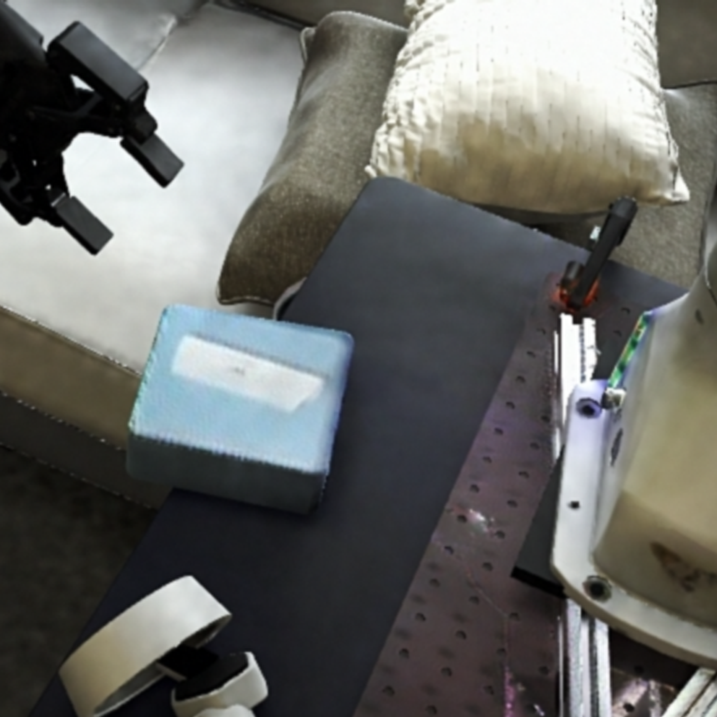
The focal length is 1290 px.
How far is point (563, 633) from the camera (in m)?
0.712
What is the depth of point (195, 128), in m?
1.540
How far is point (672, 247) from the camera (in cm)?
132.0
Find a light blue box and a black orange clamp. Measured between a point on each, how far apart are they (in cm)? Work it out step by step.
Light blue box: pixel (271, 396), depth ≈ 77.9 cm
Black orange clamp: pixel (571, 286), depth ≈ 90.6 cm
Offset across the image ≈ 22.1 cm
Depth offset = 90.6 − 77.9 = 12.7 cm
Straight-line distance = √(offset across the image² + depth offset²) = √(22.1² + 12.7²) = 25.5 cm
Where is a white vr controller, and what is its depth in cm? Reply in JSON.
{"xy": [223, 714], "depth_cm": 64.2}
